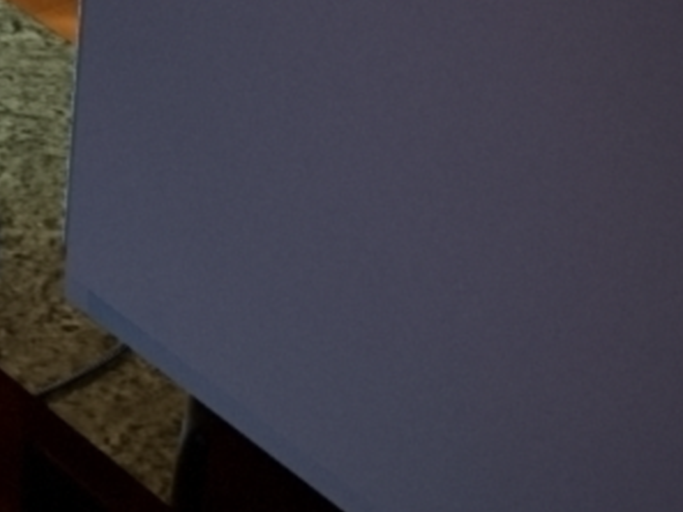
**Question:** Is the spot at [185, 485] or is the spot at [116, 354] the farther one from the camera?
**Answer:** the spot at [116, 354]

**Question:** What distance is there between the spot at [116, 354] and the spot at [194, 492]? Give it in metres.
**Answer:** roughly 0.33 meters

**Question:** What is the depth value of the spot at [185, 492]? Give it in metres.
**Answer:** roughly 1.61 meters

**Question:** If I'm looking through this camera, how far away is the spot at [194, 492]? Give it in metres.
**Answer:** roughly 1.60 meters

